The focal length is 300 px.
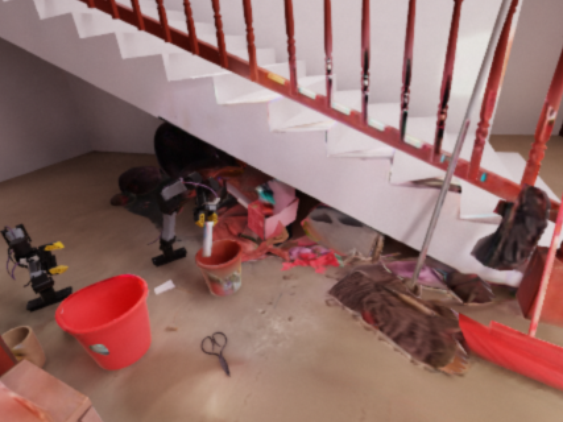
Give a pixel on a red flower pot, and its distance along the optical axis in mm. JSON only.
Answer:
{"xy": [216, 271], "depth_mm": 1363}

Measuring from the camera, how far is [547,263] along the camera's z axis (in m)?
1.019

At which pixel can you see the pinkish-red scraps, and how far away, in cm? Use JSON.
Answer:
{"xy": [319, 267], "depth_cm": 160.9}

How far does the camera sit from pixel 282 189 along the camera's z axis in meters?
1.669

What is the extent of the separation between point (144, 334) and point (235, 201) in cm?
101.5

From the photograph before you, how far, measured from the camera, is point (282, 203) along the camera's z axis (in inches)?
65.57

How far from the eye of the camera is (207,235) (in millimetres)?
1365

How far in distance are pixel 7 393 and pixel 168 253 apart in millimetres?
1183

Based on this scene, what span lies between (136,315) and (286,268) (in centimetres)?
78.9

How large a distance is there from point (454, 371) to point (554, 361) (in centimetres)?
28.6

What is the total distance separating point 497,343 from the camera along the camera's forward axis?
3.436ft

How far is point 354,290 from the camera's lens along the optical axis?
139.7cm

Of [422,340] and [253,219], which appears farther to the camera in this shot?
[253,219]

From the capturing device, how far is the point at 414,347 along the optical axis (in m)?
1.140

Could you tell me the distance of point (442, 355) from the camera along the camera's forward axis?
1.101 metres

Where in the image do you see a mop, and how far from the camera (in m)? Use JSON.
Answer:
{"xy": [438, 340], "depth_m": 1.151}

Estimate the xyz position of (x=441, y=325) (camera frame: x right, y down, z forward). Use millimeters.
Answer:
(626, 454, 1212)

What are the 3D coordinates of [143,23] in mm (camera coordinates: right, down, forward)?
(-743, -997, 1532)

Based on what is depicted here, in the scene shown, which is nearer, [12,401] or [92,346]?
[12,401]

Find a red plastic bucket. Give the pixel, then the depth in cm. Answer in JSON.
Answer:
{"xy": [98, 310], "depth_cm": 122.5}
